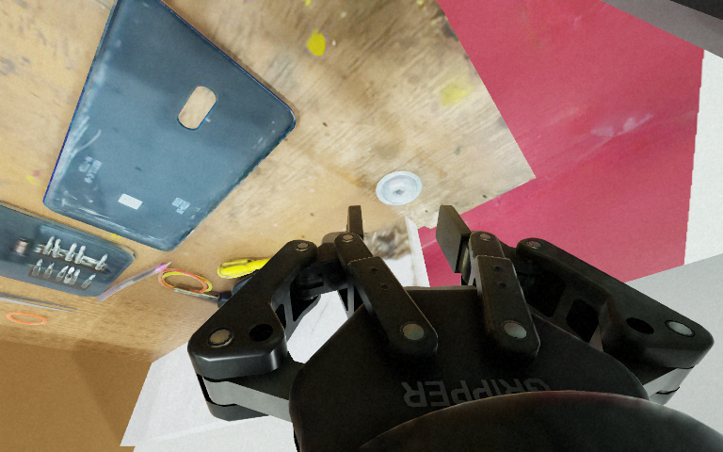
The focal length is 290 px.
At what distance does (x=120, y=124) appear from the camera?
0.491ft

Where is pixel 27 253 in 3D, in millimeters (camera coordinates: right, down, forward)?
(-258, 21, 224)

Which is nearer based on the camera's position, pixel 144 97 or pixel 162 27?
pixel 162 27

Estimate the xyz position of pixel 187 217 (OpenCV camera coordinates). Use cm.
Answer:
(-12.4, -0.6, 20.6)

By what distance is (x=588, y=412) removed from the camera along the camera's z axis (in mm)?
34

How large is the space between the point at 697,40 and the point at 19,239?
71.0 cm

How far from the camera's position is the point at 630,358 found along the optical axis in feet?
0.25

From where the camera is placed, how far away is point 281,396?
0.07 m

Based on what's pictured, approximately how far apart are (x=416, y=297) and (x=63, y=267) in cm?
29.8

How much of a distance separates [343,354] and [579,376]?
56 mm

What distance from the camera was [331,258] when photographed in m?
0.12

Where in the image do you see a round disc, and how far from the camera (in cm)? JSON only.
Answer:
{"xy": [393, 186], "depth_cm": 19.0}

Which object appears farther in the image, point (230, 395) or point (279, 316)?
point (279, 316)

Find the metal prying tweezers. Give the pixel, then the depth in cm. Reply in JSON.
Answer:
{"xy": [29, 299], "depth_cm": 28.5}

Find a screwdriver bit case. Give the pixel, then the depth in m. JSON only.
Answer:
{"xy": [17, 261], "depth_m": 0.230}

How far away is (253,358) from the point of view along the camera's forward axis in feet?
0.23

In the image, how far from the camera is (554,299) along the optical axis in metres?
0.12

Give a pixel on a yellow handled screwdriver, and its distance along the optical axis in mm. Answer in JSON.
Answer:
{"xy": [237, 268], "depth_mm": 242}

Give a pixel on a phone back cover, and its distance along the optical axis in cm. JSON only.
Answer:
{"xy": [167, 186], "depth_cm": 18.3}

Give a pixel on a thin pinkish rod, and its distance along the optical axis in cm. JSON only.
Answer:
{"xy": [138, 278], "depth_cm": 25.6}

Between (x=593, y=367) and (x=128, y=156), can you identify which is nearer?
(x=593, y=367)

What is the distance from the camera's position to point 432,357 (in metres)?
0.07

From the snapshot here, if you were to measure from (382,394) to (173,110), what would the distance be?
160 millimetres
